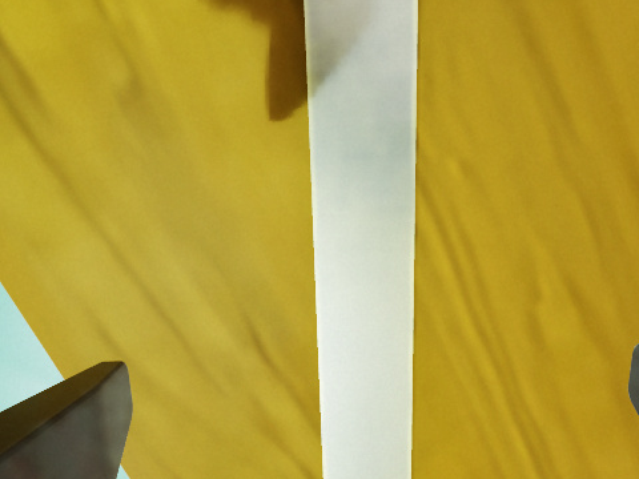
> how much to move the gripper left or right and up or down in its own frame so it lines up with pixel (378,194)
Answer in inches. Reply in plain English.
Aligning the claw with pixel (378,194) in the end effector's frame takes 0.2 inches to the right and 0.8 inches up.
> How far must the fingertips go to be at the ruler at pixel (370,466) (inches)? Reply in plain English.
The ruler at pixel (370,466) lies roughly 3.5 inches from the fingertips.
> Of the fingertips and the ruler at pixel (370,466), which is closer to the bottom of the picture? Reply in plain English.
The ruler at pixel (370,466) is closer to the bottom edge than the fingertips.
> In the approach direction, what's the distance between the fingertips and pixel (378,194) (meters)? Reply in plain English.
In the pointing direction, the distance still to close between the jaws and pixel (378,194) is 0.060 meters.
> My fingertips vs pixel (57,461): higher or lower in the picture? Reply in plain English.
In the picture, the fingertips appear higher than pixel (57,461).
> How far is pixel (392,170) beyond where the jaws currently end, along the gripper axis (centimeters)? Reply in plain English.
Counting only the direction the gripper points, pixel (392,170) is ahead of the jaw tips by 6.0 centimeters.
